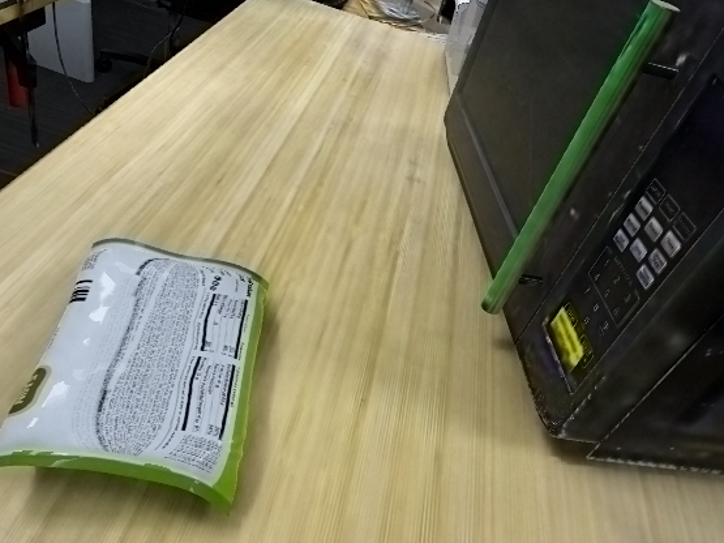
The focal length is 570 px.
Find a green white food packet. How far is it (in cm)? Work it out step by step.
Pixel: (144, 326)
Opposite edges: (43, 353), (250, 390)
Size in pixels = sqrt((250 - 43)^2 + (390 - 353)^2) = 210 px
True size: about 10.5 cm
Depth = focal length * true size / size in pixels = 570 * 10.5 / 210 = 28.5 cm
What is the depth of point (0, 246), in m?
0.384
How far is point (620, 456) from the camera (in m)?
0.357
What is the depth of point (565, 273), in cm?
36.4
